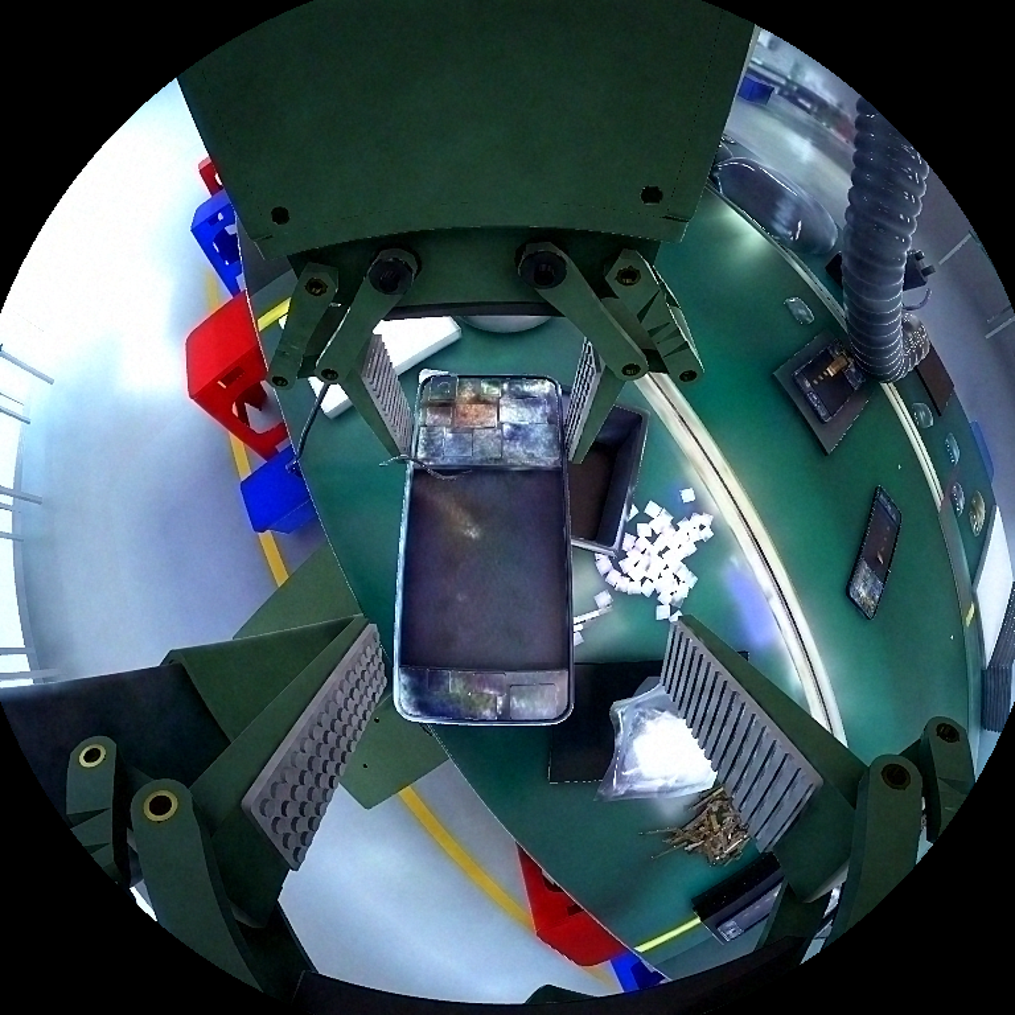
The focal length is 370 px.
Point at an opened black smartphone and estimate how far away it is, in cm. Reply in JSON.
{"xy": [834, 389], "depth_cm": 34.5}
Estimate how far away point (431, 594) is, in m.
0.16
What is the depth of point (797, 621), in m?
0.30
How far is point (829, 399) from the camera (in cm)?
34.2
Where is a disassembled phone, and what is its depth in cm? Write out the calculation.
Position in the image: (456, 520)
Edge pixels: (399, 555), (570, 544)
Span in pixels = √((570 - 399)² + (555 - 544)²) = 171 px
Physical span ≈ 7.6 cm
Distance = focal length × physical span / span in pixels = 370 × 7.6 / 171 = 16.4 cm
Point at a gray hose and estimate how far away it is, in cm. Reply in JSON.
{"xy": [875, 296], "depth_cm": 21.7}
